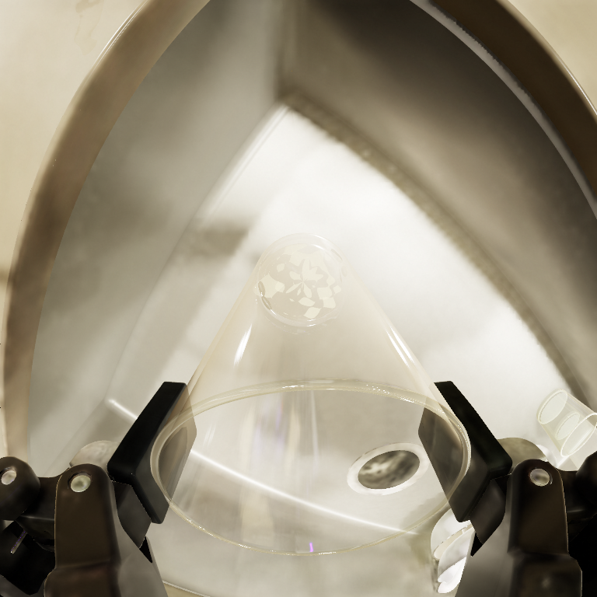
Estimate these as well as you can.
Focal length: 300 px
[request] Report the horizontal and vertical correction that brings the gripper in line with the glass seen at (x=553, y=412). (Unit: mm) Use signs: + is right and up.
[reply] [337, -174]
[request] At what distance from the camera does the glass seen at (x=553, y=412) appear in mm?
[reply] 283
